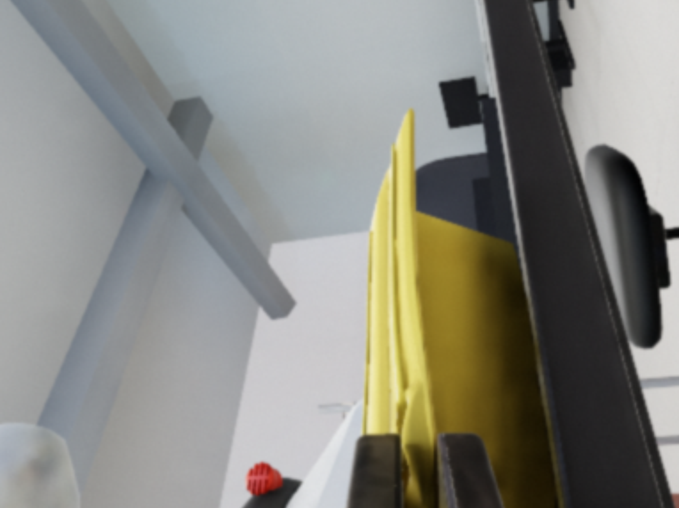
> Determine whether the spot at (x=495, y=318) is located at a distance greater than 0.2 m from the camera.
nope
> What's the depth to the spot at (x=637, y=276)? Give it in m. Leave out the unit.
1.170
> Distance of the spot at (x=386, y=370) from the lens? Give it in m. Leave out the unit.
0.122
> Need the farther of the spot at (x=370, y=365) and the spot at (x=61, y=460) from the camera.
spot at (x=61, y=460)
